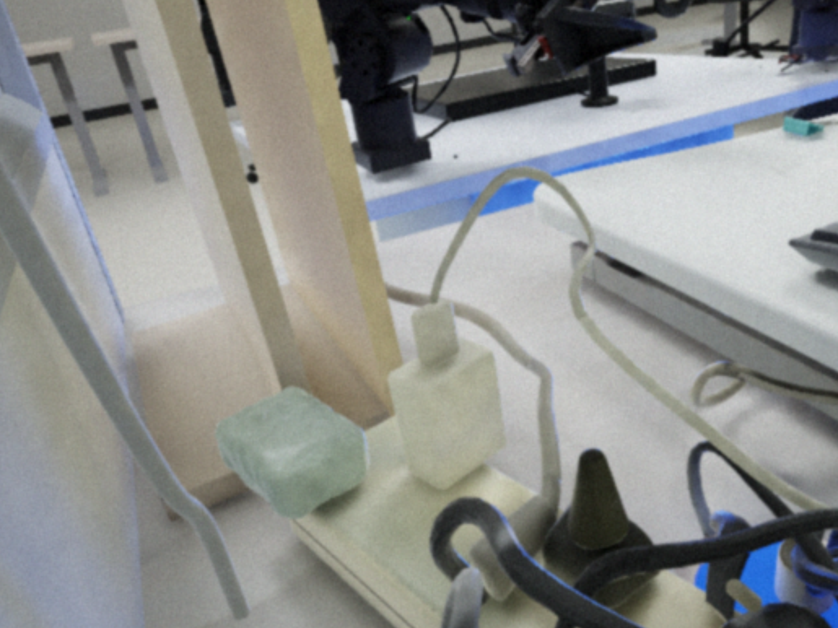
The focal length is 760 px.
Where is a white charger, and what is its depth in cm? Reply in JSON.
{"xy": [438, 405], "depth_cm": 26.8}
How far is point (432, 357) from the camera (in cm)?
27.0
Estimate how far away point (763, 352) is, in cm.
37.5
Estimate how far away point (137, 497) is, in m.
0.353
